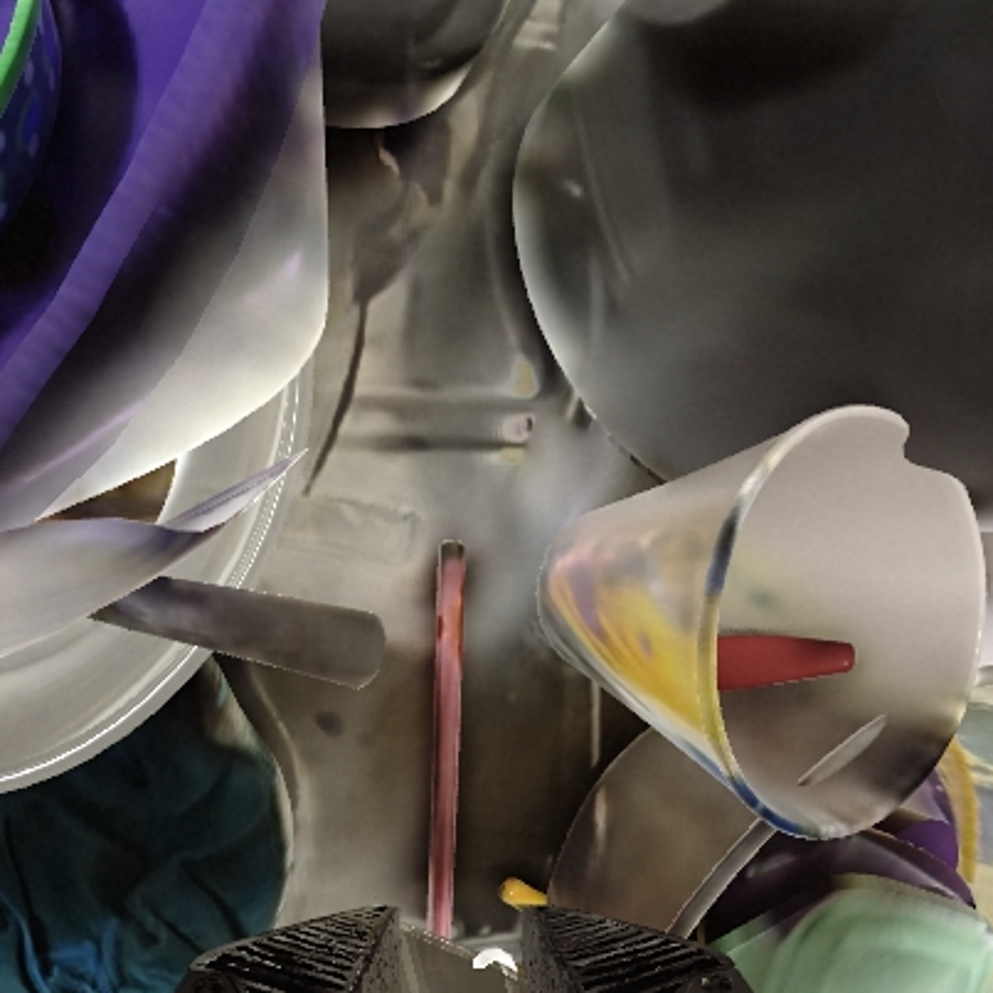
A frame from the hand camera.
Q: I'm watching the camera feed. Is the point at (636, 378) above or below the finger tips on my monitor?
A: above
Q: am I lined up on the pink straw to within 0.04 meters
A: no
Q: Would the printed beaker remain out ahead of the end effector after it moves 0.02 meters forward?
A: yes
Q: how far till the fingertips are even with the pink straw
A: about 0.069 meters
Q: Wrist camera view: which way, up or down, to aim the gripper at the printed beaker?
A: up
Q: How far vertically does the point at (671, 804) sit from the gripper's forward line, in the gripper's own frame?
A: up 0.011 meters
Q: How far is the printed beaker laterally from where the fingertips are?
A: right 0.096 meters
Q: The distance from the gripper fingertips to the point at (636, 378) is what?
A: about 0.143 meters
